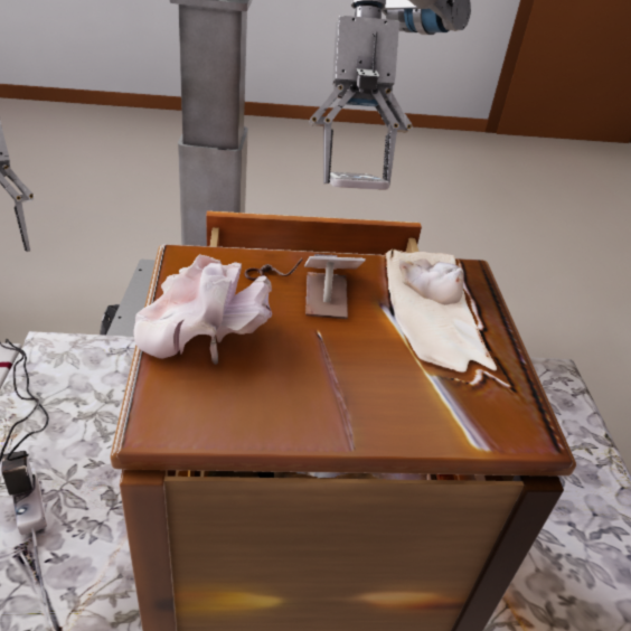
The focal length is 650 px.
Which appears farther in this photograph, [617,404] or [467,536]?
[617,404]

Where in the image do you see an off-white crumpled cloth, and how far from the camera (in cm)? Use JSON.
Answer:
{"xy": [433, 286], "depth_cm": 90.1}

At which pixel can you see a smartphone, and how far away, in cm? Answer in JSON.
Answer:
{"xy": [379, 185], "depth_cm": 85.6}

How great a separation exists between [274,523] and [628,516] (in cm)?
86.0

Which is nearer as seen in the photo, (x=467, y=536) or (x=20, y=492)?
(x=467, y=536)

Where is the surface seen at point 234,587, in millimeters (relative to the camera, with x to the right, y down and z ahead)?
(-104, 349, 834)

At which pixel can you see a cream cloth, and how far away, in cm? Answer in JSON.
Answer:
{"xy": [431, 323], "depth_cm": 85.5}

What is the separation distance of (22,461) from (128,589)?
11.13 inches

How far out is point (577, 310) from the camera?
259.6 cm

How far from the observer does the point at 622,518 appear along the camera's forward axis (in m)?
1.27

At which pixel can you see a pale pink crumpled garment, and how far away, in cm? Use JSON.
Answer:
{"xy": [156, 332], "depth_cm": 75.2}

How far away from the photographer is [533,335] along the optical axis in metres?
2.44

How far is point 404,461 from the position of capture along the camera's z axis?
69.8 centimetres

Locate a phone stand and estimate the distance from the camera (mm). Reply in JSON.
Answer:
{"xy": [323, 303], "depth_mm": 879}

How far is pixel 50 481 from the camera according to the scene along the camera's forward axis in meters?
1.20

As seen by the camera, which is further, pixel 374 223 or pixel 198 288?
pixel 374 223

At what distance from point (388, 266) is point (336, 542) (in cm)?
40.0

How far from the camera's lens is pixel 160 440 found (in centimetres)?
68.4

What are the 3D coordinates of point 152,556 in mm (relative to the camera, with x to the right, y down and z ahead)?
(-191, 283, 764)

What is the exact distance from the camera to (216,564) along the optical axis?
2.605 ft

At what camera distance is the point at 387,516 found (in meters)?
0.75

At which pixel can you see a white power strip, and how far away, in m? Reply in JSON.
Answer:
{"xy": [33, 517], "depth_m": 1.110}

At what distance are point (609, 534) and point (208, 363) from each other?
90.1 centimetres
